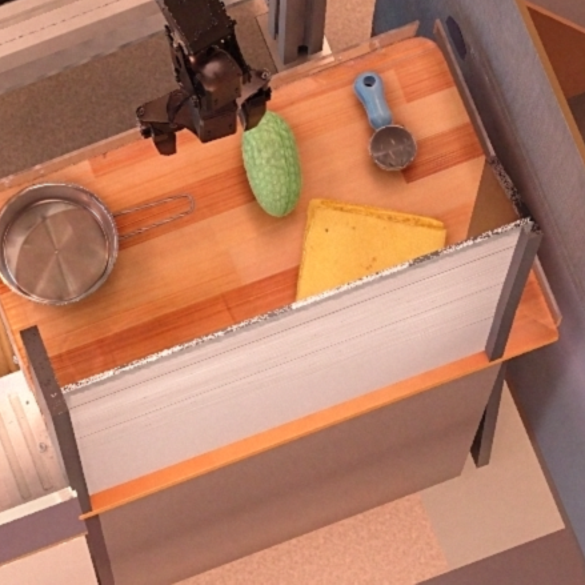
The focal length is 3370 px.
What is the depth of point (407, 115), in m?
2.606
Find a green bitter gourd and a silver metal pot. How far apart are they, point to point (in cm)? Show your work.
Green bitter gourd: at (268, 141), depth ≈ 256.1 cm
Silver metal pot: at (52, 220), depth ≈ 259.3 cm
Offset in the image plane ≈ 17.5 cm
Depth offset = 259.3 - 256.1 = 3.2 cm
Straight-line distance = √(offset in the image plane² + depth offset²) = √(17.5² + 3.2²) = 17.8 cm
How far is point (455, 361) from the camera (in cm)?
255.6
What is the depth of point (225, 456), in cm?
254.3
